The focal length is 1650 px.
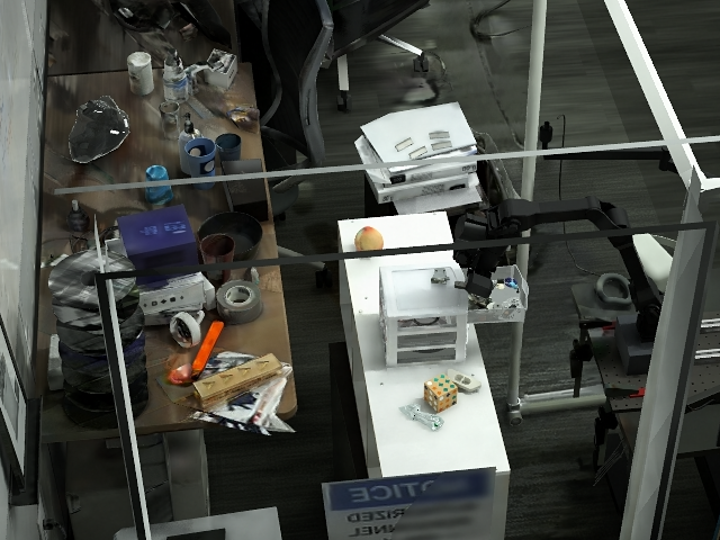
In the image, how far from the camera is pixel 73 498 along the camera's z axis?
434.0 cm

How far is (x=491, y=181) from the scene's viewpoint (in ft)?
18.099

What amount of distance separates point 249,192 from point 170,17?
0.978 metres

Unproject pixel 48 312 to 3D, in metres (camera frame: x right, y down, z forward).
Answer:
(-0.807, 0.109, 4.298)

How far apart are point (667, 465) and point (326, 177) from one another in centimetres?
321.4

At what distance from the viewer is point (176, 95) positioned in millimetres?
4917

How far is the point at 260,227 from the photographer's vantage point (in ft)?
14.567

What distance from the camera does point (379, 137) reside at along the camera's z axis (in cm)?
494.6

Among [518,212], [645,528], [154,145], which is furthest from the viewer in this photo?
[154,145]

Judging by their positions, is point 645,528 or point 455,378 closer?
point 645,528

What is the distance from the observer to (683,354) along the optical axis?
2624 millimetres

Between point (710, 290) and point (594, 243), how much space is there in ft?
4.344

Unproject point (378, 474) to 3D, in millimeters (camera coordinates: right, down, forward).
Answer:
(47, 516, 4180)

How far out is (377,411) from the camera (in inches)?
154.87

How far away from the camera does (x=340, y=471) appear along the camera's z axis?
466.9 cm

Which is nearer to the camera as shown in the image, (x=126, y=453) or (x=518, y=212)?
(x=126, y=453)

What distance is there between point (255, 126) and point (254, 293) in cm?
74.6

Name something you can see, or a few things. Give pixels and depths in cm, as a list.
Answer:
- white box [195,293]: 418.7 cm
- tan block [240,376]: 406.5 cm
- crumpled printed packaging [237,413]: 403.0 cm
- bottle [179,81]: 488.7 cm
